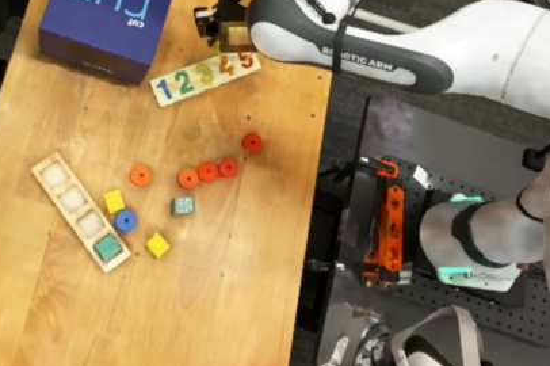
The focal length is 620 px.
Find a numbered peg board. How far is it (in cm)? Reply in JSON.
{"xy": [186, 83], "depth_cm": 113.1}
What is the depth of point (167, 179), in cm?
108.8
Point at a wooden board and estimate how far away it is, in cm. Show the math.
Position in the image: (73, 191)
Endpoints: (43, 160), (118, 264)
Apparent size = √((118 − 43)² + (264 − 160)²) = 128 px
Actual size ≈ 21.3 cm
Distance = focal length × actual size / apparent size = 620 × 21.3 / 128 = 103.2 cm
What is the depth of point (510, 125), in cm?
231.5
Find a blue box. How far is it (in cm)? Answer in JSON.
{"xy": [122, 35], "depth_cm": 101.0}
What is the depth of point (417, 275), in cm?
125.7
